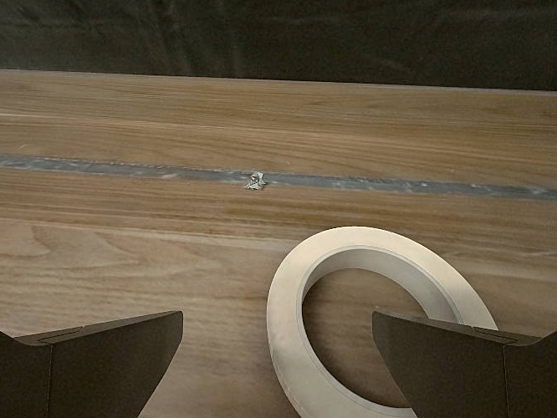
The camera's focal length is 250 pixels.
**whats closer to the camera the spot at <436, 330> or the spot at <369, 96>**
The spot at <436, 330>.

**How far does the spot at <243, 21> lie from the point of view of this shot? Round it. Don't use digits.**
Thirty-eight centimetres.

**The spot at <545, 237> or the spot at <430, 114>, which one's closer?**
The spot at <545, 237>.

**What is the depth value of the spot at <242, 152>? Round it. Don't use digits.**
Twenty-seven centimetres.

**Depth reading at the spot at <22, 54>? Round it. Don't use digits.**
Forty-five centimetres.

